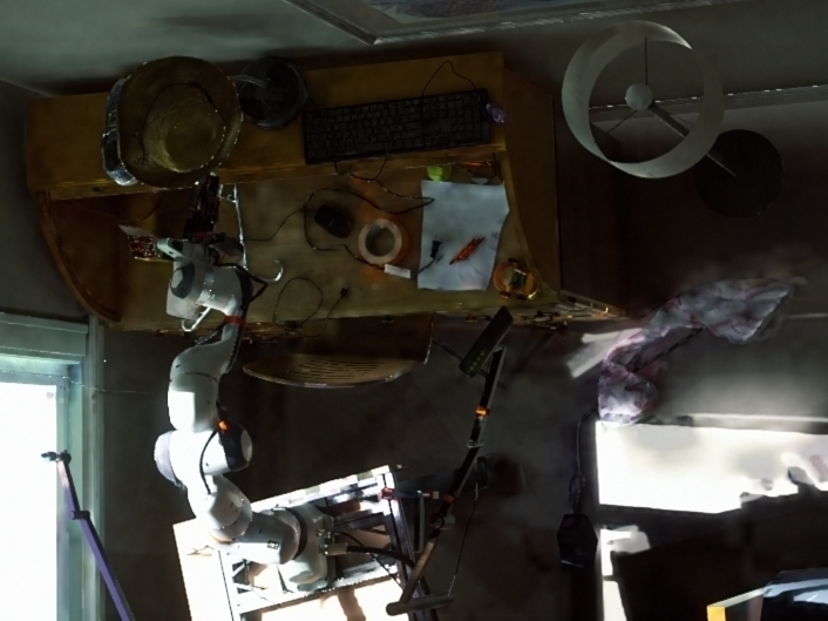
Is the breadth of the tape roll at (362, 242) smaller than 0.8 feet? (Y/N)
Y
Is the breadth of the straw hat at (182, 127) smaller than 2 feet? (Y/N)
Y
Along the viewing direction, how far away is the orange toy car at (513, 282)?
Estimated at 16 feet.
Let me know the depth of the straw hat at (182, 127).
About 14 feet from the camera.
